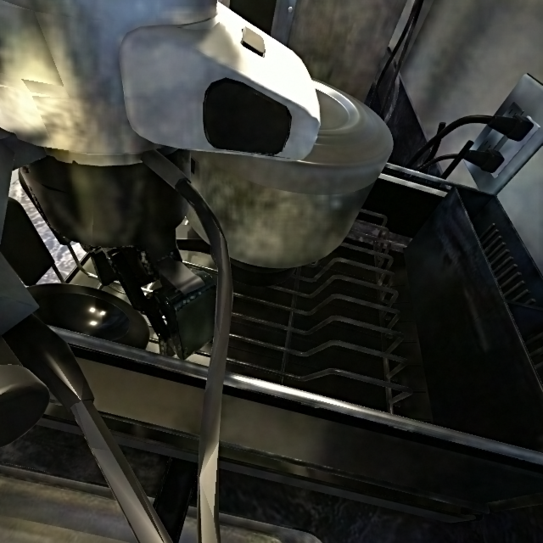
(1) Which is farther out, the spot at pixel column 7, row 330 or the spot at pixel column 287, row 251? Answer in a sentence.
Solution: I think the spot at pixel column 287, row 251.
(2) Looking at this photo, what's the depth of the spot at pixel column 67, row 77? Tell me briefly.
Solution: Roughly 0.087 metres.
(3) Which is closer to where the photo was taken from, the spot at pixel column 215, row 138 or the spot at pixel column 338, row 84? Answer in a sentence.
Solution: The spot at pixel column 215, row 138 sits closer.
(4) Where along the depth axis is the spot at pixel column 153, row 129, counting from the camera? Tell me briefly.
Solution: Maybe 0.103 metres.
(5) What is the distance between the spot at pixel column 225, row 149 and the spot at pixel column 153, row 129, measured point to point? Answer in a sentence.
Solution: The distance is about 0.026 metres.
